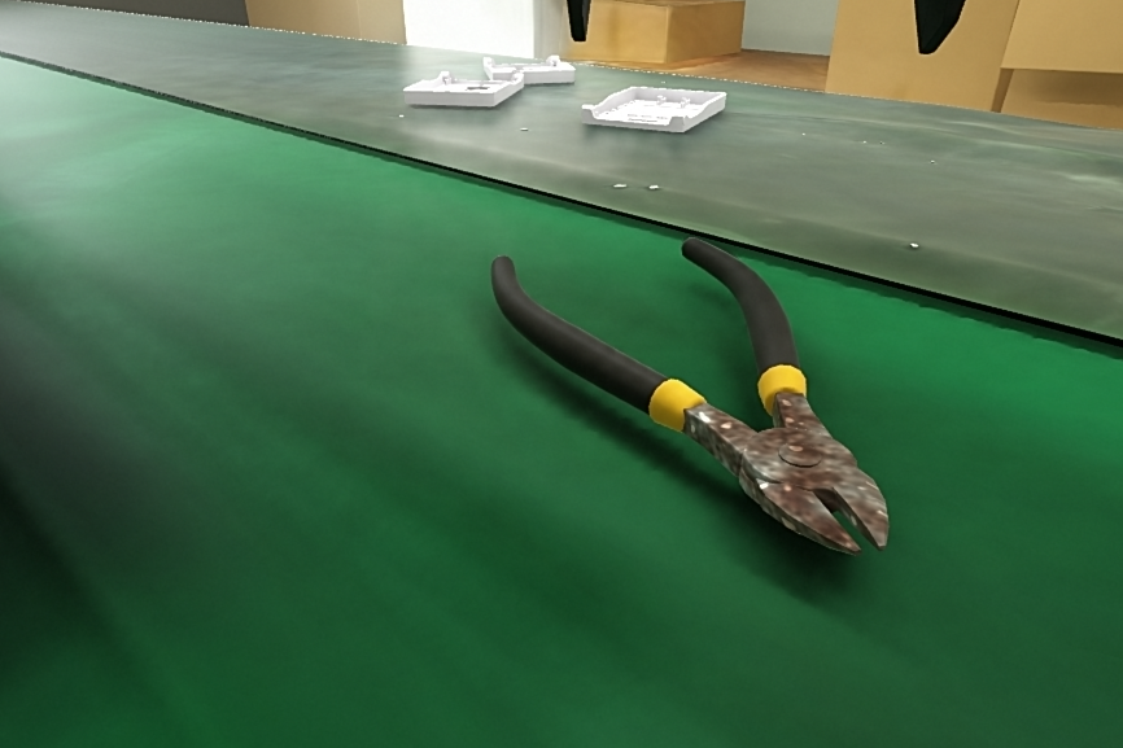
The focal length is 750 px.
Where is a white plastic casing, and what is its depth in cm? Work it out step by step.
Pixel: (435, 92)
Edges: (407, 87), (517, 90)
Span in the image = sqrt((517 - 407)^2 + (90 - 87)^2) = 110 px
True span ≈ 8.4 cm
Distance from the camera = focal length * true span / span in the image = 750 * 8.4 / 110 = 57.3 cm
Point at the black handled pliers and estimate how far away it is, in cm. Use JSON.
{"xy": [812, 471], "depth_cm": 14.6}
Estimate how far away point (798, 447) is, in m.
0.152
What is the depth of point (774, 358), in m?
0.183
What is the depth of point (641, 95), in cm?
53.0
